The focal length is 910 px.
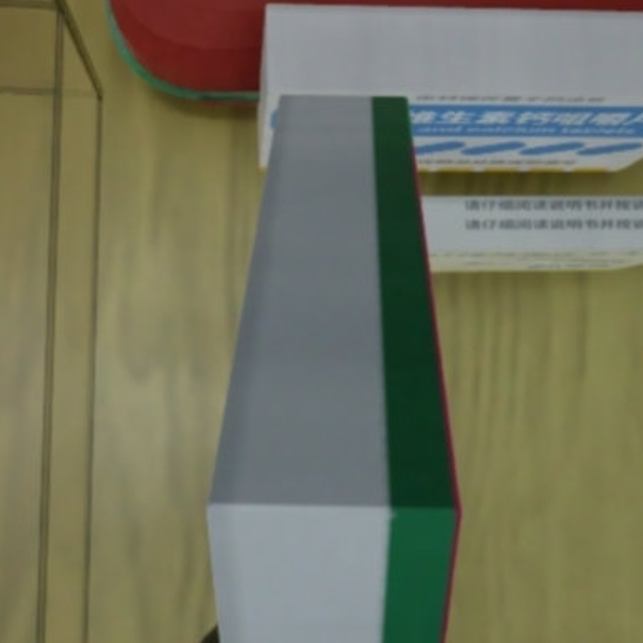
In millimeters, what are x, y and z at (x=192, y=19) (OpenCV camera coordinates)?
(-35, -81, 244)

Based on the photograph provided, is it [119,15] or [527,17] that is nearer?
[527,17]

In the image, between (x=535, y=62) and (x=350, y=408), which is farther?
(x=535, y=62)

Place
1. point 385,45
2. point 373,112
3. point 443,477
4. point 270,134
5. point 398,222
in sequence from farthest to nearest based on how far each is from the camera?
point 270,134
point 385,45
point 373,112
point 398,222
point 443,477

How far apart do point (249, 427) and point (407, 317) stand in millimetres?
19

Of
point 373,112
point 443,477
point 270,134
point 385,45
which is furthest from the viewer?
point 270,134

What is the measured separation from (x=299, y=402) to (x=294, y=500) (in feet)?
0.033

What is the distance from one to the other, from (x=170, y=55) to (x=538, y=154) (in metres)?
0.113

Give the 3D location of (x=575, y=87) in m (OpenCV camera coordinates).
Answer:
(0.061, -0.057, 0.219)

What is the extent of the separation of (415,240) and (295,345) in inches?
0.80

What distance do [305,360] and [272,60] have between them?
6.05 inches

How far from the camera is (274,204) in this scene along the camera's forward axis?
0.094 meters

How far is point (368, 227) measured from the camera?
0.090 m

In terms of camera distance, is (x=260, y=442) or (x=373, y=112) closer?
(x=260, y=442)

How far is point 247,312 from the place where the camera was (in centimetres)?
7.8

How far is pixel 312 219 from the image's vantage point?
0.092m

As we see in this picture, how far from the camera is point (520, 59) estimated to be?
21.8 cm

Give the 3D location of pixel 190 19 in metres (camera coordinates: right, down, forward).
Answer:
(-0.035, -0.081, 0.244)

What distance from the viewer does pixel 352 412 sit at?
2.66 inches

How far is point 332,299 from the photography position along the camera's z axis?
80 mm

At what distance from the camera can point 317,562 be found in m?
0.062

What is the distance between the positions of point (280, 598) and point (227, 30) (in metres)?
0.208

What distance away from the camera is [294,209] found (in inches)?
3.67
